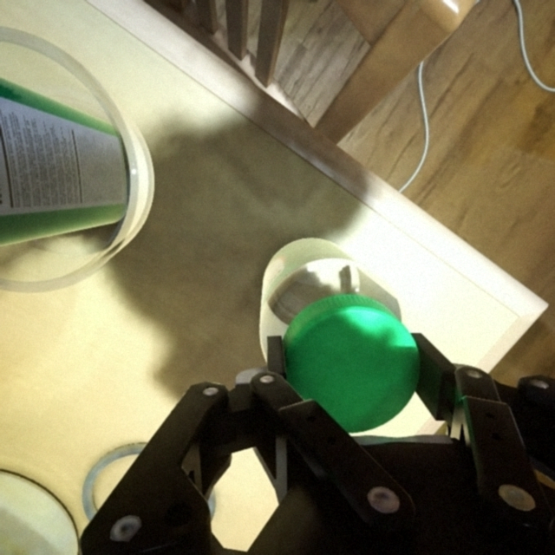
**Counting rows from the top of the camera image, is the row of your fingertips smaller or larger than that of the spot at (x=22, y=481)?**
The row number is smaller for the fingertips.

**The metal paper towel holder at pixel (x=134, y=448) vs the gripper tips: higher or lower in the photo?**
The metal paper towel holder at pixel (x=134, y=448) is lower in the photo.

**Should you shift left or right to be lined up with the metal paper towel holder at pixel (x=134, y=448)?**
Left, judging by the image.

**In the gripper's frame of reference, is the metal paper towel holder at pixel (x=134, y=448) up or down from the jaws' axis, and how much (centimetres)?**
16.6 cm down in the tool frame.

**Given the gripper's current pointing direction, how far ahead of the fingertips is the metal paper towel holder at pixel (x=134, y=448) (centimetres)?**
That'd be 13.5 cm.

